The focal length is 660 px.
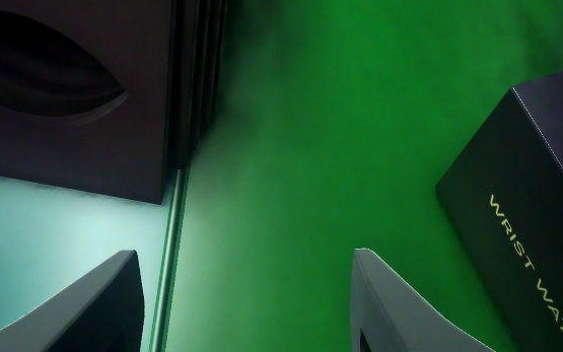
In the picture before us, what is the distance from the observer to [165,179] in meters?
0.236

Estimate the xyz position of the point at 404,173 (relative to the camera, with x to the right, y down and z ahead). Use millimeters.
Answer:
(46, -1, 251)

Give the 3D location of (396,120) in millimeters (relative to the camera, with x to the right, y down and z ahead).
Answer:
(45, -22, 261)

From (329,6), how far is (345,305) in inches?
5.09

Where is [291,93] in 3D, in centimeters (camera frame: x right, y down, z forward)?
(0.4, -3.2, 26.0)

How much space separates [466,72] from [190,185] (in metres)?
0.125

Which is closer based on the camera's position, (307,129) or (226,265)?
(226,265)

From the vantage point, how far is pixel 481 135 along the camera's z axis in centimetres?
20.9

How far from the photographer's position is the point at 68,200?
228 millimetres

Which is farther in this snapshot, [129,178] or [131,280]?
[129,178]

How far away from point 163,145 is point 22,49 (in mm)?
59

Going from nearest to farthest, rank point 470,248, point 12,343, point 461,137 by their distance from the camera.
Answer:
point 12,343 → point 470,248 → point 461,137

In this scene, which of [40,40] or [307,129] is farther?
[307,129]

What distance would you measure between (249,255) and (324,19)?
10.9 cm

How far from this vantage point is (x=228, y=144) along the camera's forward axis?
0.809 ft

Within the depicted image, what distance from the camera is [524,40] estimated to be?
11.34 inches

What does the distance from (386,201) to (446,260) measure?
0.030 m

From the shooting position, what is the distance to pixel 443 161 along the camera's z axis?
25.5 cm

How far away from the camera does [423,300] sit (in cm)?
8.7

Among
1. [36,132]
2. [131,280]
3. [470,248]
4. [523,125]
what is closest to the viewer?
[131,280]

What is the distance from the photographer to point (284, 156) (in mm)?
247

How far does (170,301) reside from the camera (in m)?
0.217

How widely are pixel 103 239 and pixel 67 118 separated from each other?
1.65 inches
